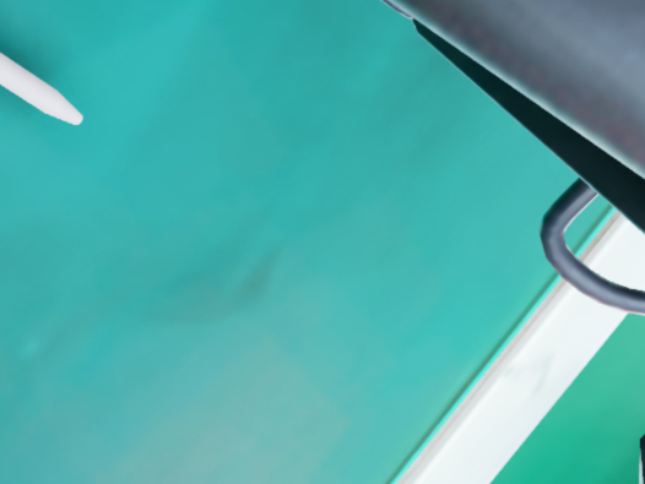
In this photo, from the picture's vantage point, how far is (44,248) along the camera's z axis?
23.6cm

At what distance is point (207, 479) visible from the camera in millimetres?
312

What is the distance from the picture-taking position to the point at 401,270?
1.023 ft

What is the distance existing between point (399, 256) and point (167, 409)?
5.9 centimetres

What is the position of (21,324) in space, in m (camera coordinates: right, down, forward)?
(-0.050, 0.013, 0.243)

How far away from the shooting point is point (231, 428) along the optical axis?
305 millimetres

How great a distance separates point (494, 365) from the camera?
14.44 inches

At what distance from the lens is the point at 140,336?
0.266m

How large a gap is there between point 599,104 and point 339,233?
18.0cm

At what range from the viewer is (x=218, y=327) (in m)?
0.281

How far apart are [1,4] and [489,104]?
0.123 metres

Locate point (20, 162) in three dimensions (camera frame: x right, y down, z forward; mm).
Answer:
(-45, -12, 221)

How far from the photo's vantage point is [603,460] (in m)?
0.476

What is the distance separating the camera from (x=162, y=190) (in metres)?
0.246

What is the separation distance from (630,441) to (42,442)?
26.4cm

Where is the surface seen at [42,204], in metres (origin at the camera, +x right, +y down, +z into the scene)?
(-0.044, -0.006, 0.229)
